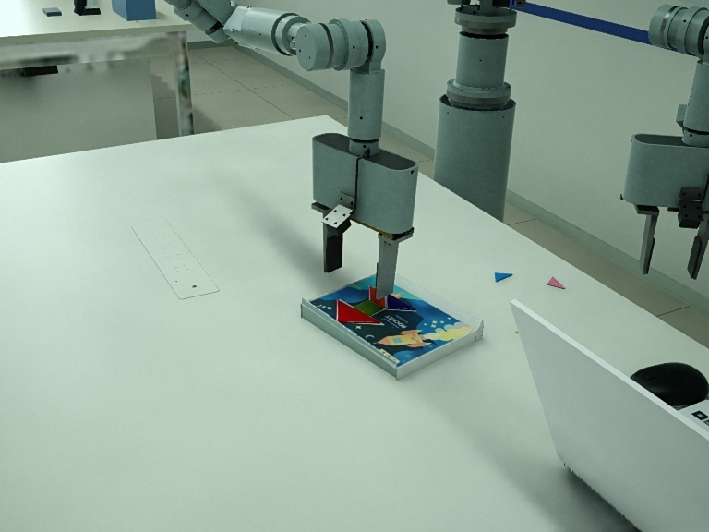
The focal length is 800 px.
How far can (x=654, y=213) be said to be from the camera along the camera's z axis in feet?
3.421

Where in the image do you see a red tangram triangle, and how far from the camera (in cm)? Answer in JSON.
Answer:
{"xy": [352, 313], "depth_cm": 107.5}

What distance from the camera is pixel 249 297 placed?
3.803 feet

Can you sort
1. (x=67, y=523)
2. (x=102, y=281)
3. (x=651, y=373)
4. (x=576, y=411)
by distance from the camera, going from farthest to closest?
(x=102, y=281)
(x=651, y=373)
(x=67, y=523)
(x=576, y=411)

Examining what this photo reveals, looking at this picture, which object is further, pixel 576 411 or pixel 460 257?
pixel 460 257

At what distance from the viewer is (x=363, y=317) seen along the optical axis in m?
1.068

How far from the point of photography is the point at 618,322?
1.121 m

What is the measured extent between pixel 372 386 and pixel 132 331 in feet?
1.119

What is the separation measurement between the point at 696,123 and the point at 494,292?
1.207ft

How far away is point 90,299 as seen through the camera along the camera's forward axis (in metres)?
1.143

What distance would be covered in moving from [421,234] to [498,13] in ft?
1.716

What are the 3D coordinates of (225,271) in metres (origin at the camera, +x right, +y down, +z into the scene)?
(-0.199, 0.008, 1.232)

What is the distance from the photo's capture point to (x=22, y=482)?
31.88 inches

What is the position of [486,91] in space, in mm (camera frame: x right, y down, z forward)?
(268, -355, 1622)

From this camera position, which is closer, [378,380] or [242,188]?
[378,380]

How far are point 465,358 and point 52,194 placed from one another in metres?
0.883

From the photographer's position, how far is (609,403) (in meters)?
0.638

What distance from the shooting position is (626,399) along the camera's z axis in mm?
607
